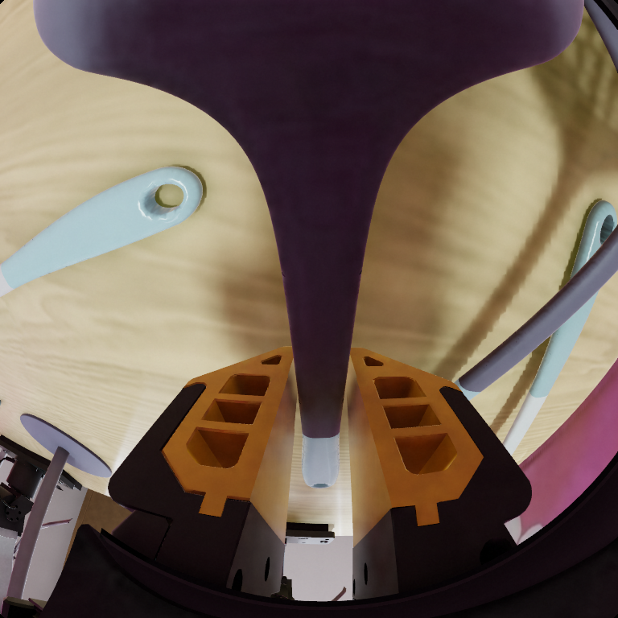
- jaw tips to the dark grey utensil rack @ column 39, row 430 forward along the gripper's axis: 0.7 inches
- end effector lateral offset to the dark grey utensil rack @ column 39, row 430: left 13.4 inches
